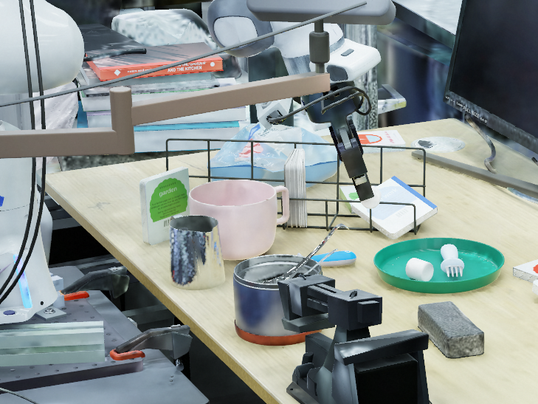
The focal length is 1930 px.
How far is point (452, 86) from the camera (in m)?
3.289
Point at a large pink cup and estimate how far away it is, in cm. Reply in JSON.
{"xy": [254, 209], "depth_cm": 273.3}
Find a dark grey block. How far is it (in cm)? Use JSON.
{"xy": [457, 340], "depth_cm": 243.5}
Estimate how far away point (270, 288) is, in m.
2.446
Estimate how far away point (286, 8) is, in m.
2.236
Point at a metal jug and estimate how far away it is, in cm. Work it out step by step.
Pixel: (187, 243)
Opposite edges: (169, 252), (222, 251)
Apparent span = sqrt((222 - 169)**2 + (252 - 251)**2) = 53 px
True span ~ 7.1 cm
Depth = focal length * true span / apparent span = 1930 * 7.1 / 53 = 258.5 cm
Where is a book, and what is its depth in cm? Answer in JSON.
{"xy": [173, 88], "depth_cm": 336.8}
